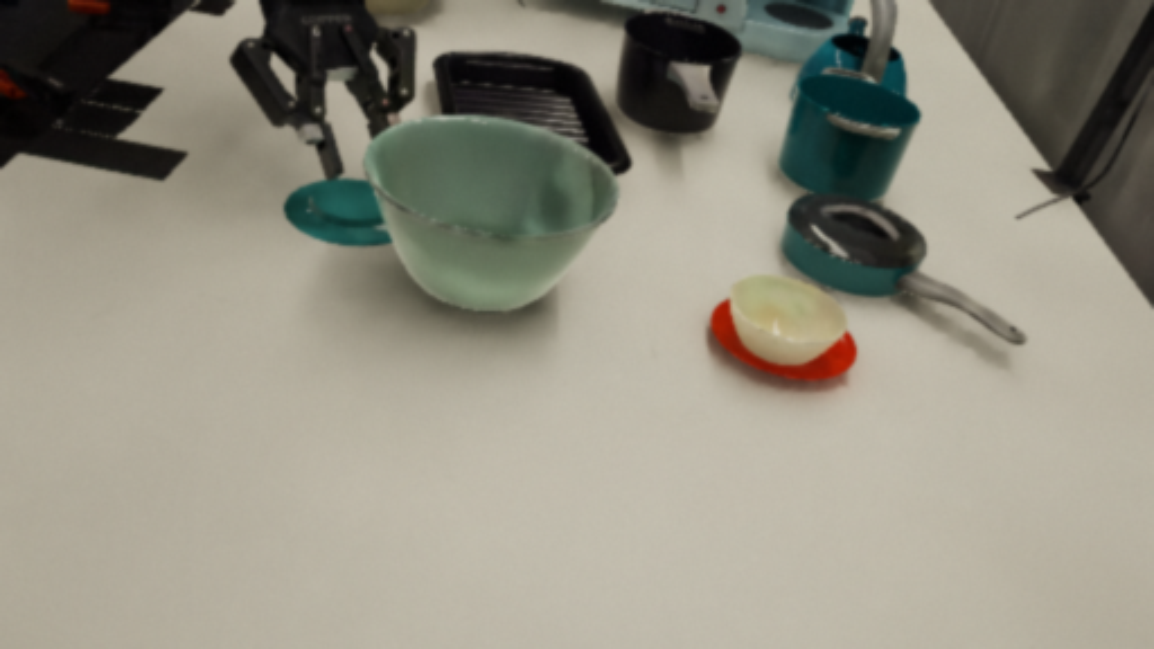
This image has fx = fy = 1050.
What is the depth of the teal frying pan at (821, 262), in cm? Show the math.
True size ~ 17.8 cm
Opposite edges: (779, 240), (1004, 319)
Apparent size = sqrt((1004 - 779)**2 + (319 - 240)**2) = 238 px
Depth = focal length * true size / apparent size = 1050 * 17.8 / 238 = 78.5 cm
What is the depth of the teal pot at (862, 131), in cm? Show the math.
True size ~ 10.6 cm
Opposite edges: (789, 117), (903, 155)
Apparent size = sqrt((903 - 789)**2 + (155 - 117)**2) = 120 px
Depth = focal length * true size / apparent size = 1050 * 10.6 / 120 = 92.8 cm
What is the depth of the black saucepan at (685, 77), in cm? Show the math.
True size ~ 10.8 cm
Opposite edges: (620, 56), (727, 92)
Apparent size = sqrt((727 - 620)**2 + (92 - 56)**2) = 113 px
Depth = focal length * true size / apparent size = 1050 * 10.8 / 113 = 100.4 cm
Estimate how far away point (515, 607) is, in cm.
51.2
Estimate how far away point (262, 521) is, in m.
0.528
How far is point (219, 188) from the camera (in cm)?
78.6
